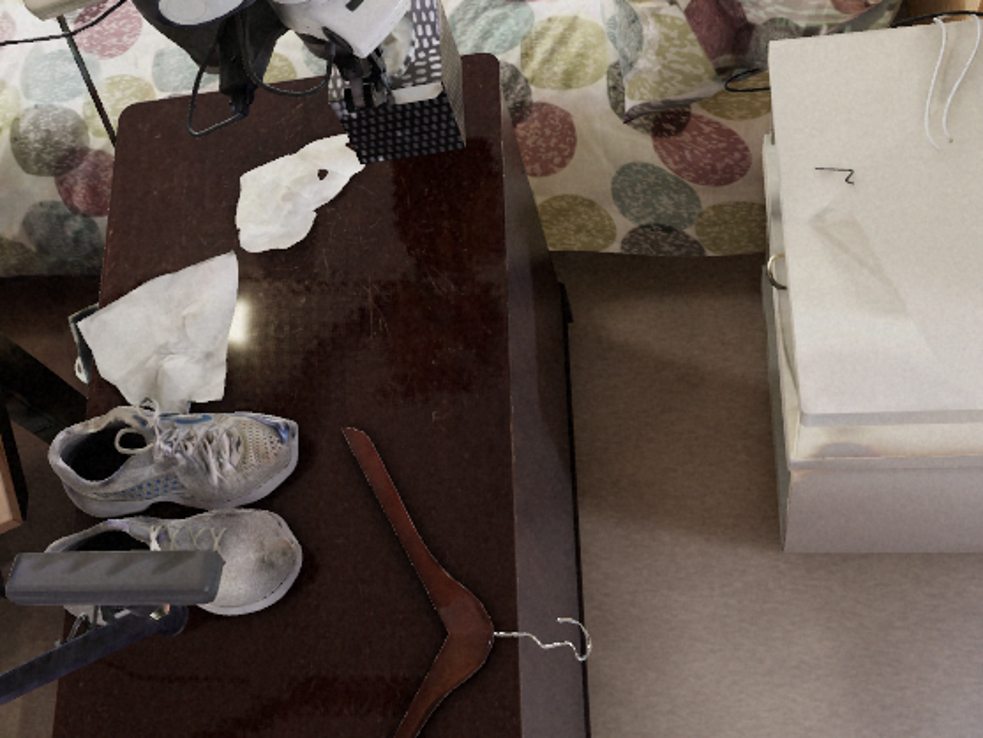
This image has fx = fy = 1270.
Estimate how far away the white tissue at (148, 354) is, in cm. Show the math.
Physical size ≈ 16.6 cm
Endpoints: (100, 375), (232, 319)
Size in pixels = sqrt((232 - 100)^2 + (375 - 319)^2) = 143 px
Distance from the camera = focal length * physical size / size in pixels = 1270 * 16.6 / 143 = 147.4 cm
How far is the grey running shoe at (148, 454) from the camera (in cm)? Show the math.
Physical size ≈ 25.6 cm
Endpoints: (49, 462), (297, 444)
Size in pixels = sqrt((297 - 49)^2 + (462 - 444)^2) = 249 px
Distance from the camera = focal length * physical size / size in pixels = 1270 * 25.6 / 249 = 130.6 cm
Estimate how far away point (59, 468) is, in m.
1.312
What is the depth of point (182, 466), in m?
1.303
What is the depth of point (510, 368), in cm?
136.9
